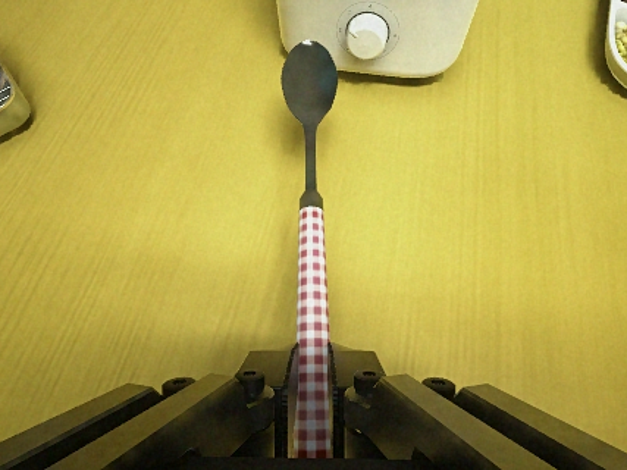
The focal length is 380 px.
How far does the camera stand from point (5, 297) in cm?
20.8

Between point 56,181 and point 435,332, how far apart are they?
0.243 m

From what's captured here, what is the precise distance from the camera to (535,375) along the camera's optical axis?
0.188m

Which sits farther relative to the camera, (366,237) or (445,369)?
(366,237)

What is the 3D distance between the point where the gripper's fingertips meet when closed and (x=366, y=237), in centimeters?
9.3

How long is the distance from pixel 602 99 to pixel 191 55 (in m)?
0.299

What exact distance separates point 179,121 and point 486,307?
225 millimetres

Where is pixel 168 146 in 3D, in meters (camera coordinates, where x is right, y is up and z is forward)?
(-0.095, 0.058, 0.250)

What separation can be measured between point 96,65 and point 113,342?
8.18 inches

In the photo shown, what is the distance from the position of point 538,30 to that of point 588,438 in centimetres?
34.2

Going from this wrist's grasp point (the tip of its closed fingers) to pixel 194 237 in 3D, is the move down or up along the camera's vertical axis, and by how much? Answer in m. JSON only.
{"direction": "up", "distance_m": 0.042}

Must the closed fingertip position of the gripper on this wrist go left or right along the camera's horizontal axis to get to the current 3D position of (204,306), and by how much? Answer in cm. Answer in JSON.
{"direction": "left", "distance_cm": 5.8}

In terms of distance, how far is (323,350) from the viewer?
13.1cm

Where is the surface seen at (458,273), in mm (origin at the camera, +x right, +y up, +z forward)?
(81, -22, 211)

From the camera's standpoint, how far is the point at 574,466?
0.042m

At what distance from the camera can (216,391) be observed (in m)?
0.061

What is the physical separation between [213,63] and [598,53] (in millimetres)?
289

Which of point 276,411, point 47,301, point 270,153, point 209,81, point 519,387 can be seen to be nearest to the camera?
point 276,411

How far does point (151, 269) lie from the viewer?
0.214 meters

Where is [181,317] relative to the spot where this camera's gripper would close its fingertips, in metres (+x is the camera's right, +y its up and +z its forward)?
(-0.070, -0.001, 0.058)

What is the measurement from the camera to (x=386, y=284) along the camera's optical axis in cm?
20.9

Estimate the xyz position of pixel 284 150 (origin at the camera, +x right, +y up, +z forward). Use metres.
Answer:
(-0.019, 0.055, 0.248)

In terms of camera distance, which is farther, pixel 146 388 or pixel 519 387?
pixel 519 387

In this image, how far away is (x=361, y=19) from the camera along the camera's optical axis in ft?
0.728

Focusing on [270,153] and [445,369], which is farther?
[270,153]

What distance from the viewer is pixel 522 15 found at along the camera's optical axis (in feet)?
0.993

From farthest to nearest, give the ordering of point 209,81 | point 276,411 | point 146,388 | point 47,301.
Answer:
point 209,81 → point 47,301 → point 276,411 → point 146,388
